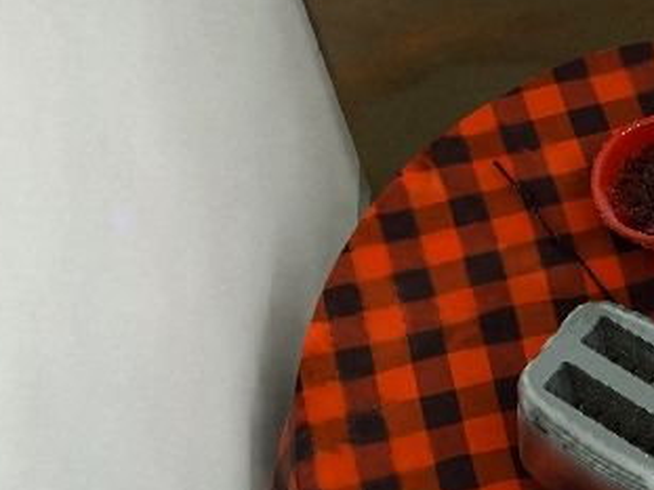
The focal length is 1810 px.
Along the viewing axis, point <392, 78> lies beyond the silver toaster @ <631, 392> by 1.00 metres.
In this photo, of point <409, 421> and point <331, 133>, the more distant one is point <331, 133>.
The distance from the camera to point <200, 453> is 1.84 metres.
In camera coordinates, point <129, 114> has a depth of 1.69 metres.
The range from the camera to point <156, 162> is 1.77 metres.
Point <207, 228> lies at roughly 1.94 metres from the camera.
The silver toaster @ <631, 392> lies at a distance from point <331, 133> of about 1.10 metres.
